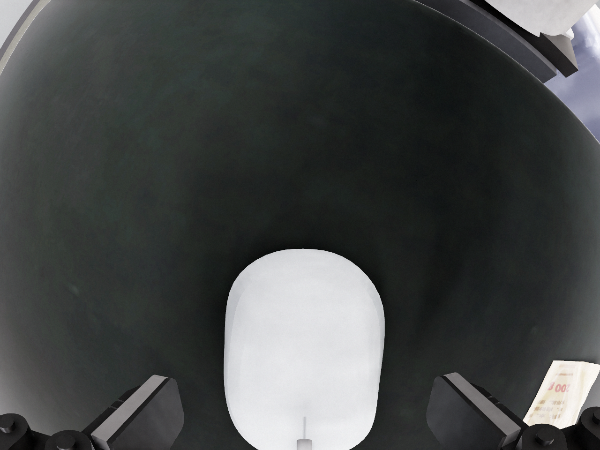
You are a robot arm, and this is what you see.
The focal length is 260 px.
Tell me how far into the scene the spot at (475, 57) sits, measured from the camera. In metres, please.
~0.109 metres.
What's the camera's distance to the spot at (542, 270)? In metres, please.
~0.105 metres.
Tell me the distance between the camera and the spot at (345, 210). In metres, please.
~0.105 metres.
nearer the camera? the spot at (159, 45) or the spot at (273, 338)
The spot at (273, 338).
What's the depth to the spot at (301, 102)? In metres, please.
~0.107 metres.
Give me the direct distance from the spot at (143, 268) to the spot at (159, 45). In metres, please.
~0.124 metres.
